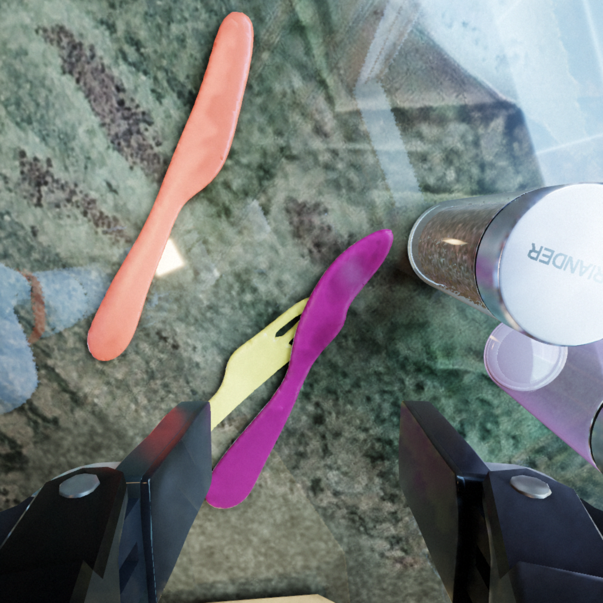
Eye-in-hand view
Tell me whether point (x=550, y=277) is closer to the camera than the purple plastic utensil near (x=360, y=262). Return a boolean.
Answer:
True
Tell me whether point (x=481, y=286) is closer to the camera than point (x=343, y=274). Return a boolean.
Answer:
True
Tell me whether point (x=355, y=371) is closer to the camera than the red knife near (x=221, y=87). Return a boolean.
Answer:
False
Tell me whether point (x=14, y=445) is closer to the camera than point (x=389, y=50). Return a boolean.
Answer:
False
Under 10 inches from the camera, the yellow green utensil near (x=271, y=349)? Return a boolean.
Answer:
True
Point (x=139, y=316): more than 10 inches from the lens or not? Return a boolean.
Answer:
False
